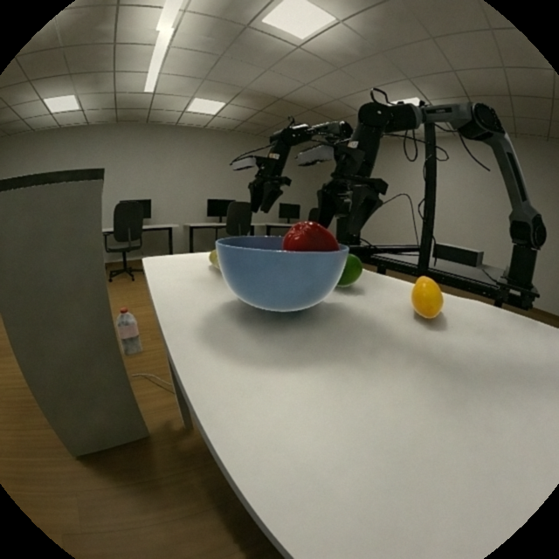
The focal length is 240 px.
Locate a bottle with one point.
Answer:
(128, 322)

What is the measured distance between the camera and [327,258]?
0.28 m

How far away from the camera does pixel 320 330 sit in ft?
0.98

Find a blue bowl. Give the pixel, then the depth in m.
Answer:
(287,272), 0.269 m

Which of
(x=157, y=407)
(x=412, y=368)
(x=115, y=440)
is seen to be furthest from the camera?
(x=157, y=407)

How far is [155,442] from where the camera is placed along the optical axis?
75.2cm

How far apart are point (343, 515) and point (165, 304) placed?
0.36 m

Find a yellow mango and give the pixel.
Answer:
(422, 301)

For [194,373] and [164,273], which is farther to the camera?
[164,273]

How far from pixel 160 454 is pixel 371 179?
112.7 cm

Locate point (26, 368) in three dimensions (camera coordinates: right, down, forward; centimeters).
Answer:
(-81.5, 28.6, 41.4)

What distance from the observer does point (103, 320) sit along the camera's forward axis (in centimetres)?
60.9

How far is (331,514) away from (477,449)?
0.12 metres

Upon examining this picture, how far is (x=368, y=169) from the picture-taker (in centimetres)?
36.0

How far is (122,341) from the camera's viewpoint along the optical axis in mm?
1281

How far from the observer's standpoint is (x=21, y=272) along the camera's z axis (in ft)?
1.29

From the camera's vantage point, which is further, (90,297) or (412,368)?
(90,297)

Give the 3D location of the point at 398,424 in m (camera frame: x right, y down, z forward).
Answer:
(0.090, 0.109, 0.141)

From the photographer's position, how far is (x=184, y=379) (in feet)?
0.61

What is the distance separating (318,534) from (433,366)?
208 mm
